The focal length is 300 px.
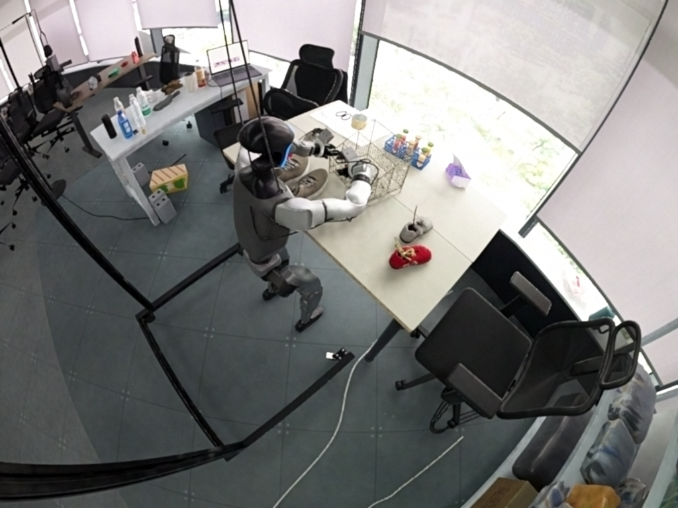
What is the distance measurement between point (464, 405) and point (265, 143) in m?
1.70

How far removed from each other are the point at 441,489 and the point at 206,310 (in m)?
1.75

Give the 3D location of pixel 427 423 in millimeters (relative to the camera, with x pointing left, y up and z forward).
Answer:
(-498, -953, 1429)

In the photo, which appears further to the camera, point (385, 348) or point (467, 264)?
point (385, 348)

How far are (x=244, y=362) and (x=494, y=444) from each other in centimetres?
157.9

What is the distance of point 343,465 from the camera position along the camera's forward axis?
127.9 centimetres

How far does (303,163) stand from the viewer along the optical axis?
4.000 ft

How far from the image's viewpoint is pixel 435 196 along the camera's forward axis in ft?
4.17

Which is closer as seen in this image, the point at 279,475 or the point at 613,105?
the point at 613,105

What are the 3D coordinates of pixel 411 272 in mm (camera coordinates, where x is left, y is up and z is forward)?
(-262, -68, 1045)

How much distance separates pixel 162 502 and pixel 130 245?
1.79 meters

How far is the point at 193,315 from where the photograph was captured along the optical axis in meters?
1.65

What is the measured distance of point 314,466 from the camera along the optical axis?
1266 millimetres

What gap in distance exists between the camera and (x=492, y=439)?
1368 millimetres

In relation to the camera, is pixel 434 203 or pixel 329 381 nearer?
pixel 434 203

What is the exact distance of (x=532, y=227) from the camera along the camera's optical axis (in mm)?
1459

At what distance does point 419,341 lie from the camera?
169.5 cm
